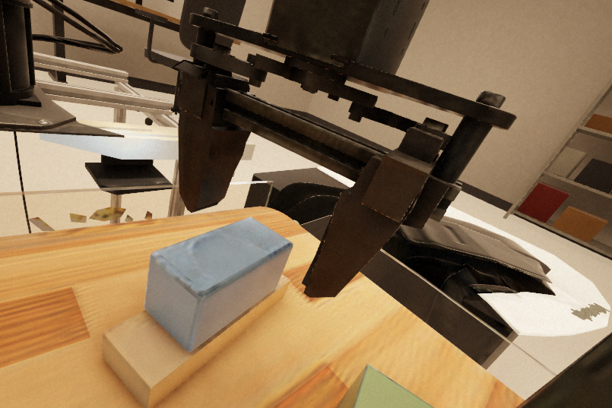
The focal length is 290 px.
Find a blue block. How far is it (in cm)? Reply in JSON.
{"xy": [192, 306], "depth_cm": 9.7}
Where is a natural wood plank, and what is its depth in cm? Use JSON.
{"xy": [148, 343], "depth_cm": 10.7}
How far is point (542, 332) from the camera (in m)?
0.313
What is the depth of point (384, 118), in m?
0.090
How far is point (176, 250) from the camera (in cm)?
11.0
